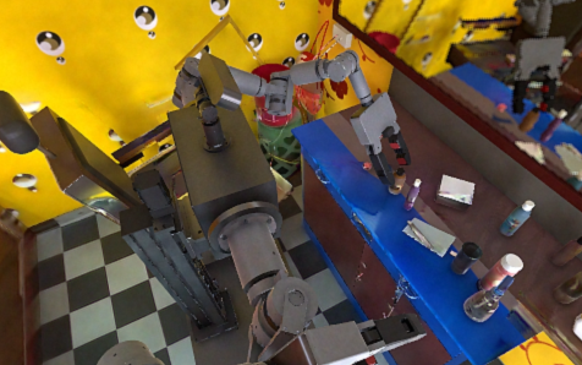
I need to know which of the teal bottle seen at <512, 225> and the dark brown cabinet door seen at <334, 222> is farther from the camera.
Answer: dark brown cabinet door
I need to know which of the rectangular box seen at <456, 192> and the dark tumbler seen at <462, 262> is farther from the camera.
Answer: rectangular box
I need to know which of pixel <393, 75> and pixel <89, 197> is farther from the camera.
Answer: pixel <393, 75>
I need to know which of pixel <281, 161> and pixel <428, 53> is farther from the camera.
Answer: pixel <281, 161>
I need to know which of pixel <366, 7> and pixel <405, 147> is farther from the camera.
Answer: pixel <366, 7>
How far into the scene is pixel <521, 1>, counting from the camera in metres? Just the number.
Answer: 1.01
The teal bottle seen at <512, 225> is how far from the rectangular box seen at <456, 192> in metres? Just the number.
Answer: 0.21
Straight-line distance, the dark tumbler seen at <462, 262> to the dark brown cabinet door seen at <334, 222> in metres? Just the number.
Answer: 0.69
